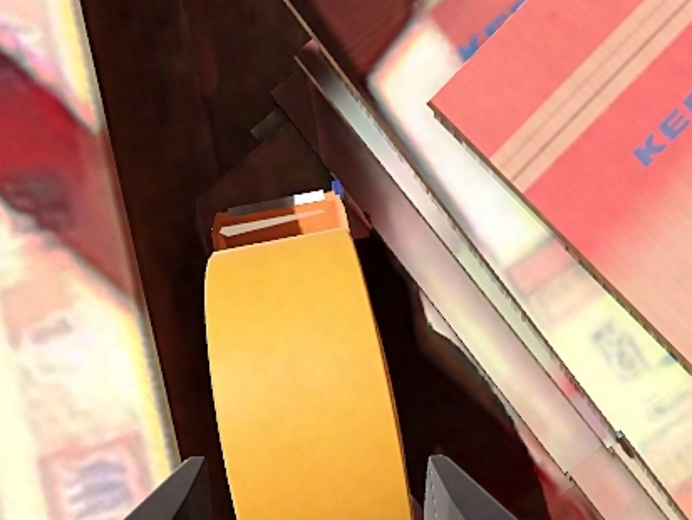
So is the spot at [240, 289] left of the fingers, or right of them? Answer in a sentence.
To center on the spot at [240, 289], the arm must translate left.
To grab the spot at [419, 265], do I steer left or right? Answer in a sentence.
To grasp the spot at [419, 265], the jaws have to slide right.
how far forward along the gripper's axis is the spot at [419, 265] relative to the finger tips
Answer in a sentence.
In the gripper's forward direction, the gap from the tips to the spot at [419, 265] measures 24.8cm.
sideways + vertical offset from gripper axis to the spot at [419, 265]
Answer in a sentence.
In the gripper frame, pointing the fingers straight at the spot at [419, 265] calls for a shift of 5.6cm to the right and 7.1cm down.
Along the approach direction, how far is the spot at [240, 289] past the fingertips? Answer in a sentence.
Along where the gripper points, the separation between its tips and the spot at [240, 289] is 12.2cm.
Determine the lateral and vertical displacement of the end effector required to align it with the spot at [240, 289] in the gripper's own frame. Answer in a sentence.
Aligning the claw with the spot at [240, 289] in the gripper frame takes 2.5cm to the left and 2.4cm down.
